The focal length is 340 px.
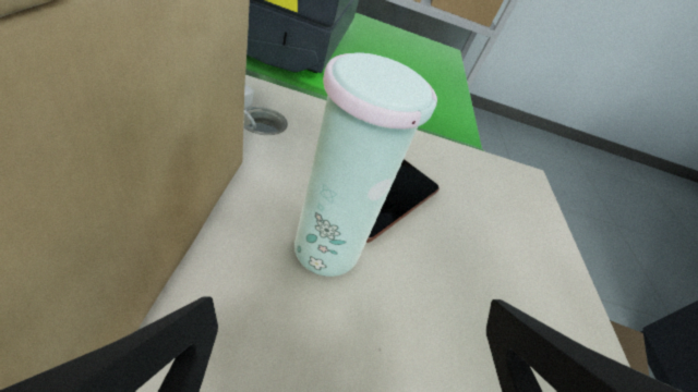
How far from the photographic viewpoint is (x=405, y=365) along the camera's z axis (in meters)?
0.30

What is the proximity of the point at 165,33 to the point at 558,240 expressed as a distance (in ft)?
1.73

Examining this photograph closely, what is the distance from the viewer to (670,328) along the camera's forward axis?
1266 mm

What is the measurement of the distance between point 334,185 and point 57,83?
0.551 feet

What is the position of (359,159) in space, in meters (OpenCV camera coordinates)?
(0.007, -0.026, 0.239)

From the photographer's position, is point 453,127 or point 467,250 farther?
point 453,127

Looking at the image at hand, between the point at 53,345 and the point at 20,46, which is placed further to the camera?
the point at 53,345

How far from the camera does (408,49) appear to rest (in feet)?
3.19

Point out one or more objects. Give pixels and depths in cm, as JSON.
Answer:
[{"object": "mint green water bottle", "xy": [358, 94], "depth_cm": 20.9}]

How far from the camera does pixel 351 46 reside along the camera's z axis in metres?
0.87

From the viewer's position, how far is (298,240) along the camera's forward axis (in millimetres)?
333

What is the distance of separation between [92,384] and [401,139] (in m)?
0.21

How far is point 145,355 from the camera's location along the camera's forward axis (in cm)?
7.7

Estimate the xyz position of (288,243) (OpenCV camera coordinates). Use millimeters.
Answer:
(-64, 50, 357)

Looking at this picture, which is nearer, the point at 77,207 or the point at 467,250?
the point at 77,207

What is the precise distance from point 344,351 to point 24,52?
0.909 ft

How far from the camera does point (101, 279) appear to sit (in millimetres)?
197

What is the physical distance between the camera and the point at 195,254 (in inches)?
12.58
